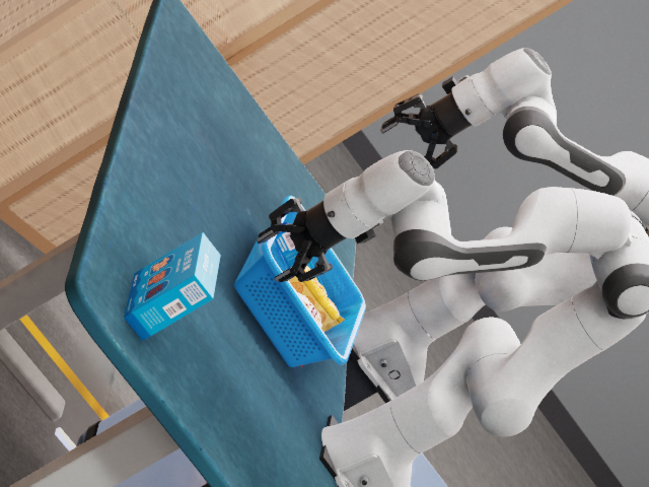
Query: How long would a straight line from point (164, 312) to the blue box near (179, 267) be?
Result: 0.08 m
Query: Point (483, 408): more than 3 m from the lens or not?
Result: yes
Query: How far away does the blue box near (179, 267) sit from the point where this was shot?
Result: 3.87 m
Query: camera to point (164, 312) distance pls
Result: 3.84 m
